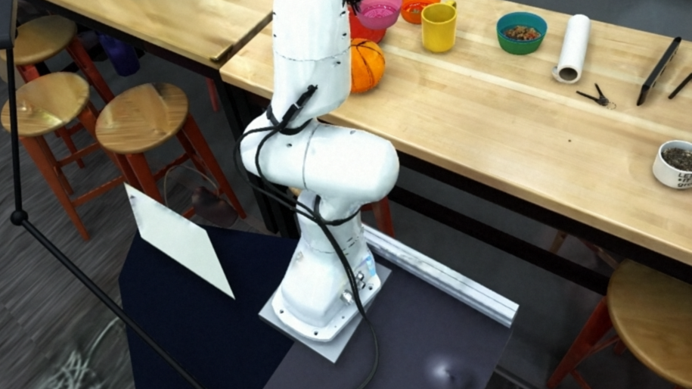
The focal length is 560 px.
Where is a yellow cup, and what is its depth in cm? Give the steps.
Pixel: (436, 26)
Edge pixels: (439, 3), (439, 52)
Apparent size = 52 - 3 = 49 px
Real size ≈ 12.7 cm
Distance = focal length * real size / apparent size = 560 * 12.7 / 49 = 145.1 cm
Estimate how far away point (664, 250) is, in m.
1.017
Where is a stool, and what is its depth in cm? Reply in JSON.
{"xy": [141, 106], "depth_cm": 197.7}
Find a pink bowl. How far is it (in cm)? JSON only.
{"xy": [385, 1], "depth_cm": 141.9}
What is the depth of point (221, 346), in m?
1.074
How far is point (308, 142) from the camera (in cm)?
84.4
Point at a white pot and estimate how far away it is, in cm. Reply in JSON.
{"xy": [659, 167], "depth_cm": 107.3}
